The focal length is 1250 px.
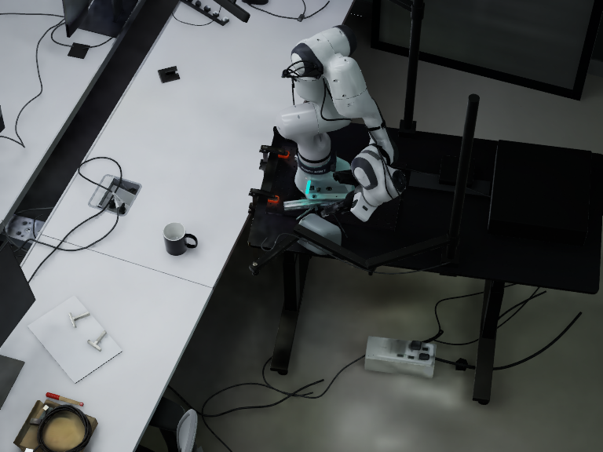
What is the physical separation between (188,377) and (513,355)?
132.1 cm

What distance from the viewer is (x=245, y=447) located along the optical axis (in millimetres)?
4842

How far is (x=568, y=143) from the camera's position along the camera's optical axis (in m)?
5.711

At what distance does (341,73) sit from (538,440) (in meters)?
1.857

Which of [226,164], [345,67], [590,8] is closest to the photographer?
[345,67]

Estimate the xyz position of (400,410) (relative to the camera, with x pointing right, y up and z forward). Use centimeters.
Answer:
(39.2, -72.6, 492.9)

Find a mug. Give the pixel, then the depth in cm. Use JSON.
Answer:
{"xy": [170, 232], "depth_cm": 449.0}

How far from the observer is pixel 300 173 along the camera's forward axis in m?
4.325

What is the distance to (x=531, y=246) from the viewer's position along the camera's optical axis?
4282mm

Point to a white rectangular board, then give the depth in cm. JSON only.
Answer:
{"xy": [82, 343], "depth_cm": 426.8}

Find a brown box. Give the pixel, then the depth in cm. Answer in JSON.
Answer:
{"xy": [67, 433], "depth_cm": 402.8}

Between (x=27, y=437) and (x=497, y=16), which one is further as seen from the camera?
(x=497, y=16)

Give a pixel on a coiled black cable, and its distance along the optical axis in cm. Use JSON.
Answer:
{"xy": [76, 411], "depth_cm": 405.8}

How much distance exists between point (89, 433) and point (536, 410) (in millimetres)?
1846

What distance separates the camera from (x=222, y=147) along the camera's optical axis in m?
4.775

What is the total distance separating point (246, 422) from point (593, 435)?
134.9 centimetres

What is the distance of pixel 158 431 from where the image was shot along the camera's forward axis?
4888 millimetres

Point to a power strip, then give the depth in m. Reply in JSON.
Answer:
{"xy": [381, 348], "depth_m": 4.975}

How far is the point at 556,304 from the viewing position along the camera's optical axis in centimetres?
520.8

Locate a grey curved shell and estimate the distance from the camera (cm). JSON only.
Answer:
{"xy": [327, 226], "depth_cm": 421.1}

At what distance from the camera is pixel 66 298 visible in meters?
4.382

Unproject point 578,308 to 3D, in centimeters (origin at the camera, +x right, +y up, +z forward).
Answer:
(115.0, -34.1, 519.5)

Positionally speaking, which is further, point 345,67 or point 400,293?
point 400,293
